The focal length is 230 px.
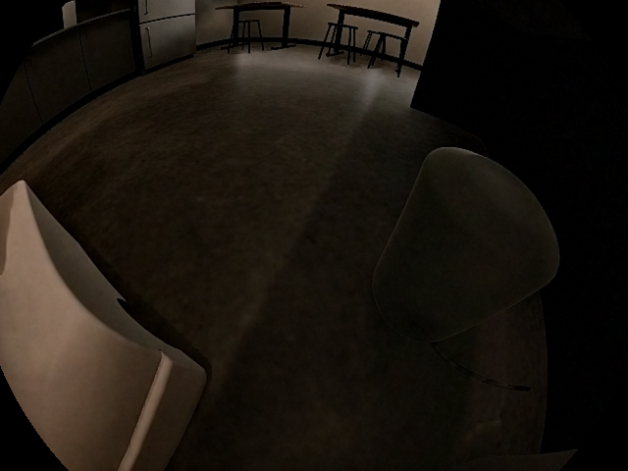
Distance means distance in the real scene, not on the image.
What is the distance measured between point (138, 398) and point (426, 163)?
0.428 meters

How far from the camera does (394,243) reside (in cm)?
35.1

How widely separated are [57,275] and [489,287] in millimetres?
423

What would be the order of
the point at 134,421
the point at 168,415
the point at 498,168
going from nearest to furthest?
the point at 134,421, the point at 168,415, the point at 498,168

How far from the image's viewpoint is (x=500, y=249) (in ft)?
0.600

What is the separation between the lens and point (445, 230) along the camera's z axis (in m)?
0.224

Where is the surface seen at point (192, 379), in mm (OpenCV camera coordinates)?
(-157, 186, 236)

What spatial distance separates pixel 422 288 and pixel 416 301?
0.032 meters

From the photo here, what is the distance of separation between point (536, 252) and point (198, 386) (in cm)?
45.6

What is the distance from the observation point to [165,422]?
6.72 inches

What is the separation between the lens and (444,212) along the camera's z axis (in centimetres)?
22.2

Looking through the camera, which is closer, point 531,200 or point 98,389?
point 98,389

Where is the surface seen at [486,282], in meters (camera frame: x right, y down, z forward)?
(0.187, 0.051, 0.203)

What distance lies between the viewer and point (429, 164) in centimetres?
26.5

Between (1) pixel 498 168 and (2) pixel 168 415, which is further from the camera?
(1) pixel 498 168

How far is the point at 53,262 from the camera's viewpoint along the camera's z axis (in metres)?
0.116

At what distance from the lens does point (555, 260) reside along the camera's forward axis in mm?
183

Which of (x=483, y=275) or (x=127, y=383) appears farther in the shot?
(x=483, y=275)

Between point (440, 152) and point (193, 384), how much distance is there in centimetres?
46.3

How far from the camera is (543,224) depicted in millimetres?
200

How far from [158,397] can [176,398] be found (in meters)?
0.038

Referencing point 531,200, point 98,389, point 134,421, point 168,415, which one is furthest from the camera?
point 531,200

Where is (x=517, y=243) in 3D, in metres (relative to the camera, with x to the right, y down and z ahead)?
(0.215, 0.009, 0.182)
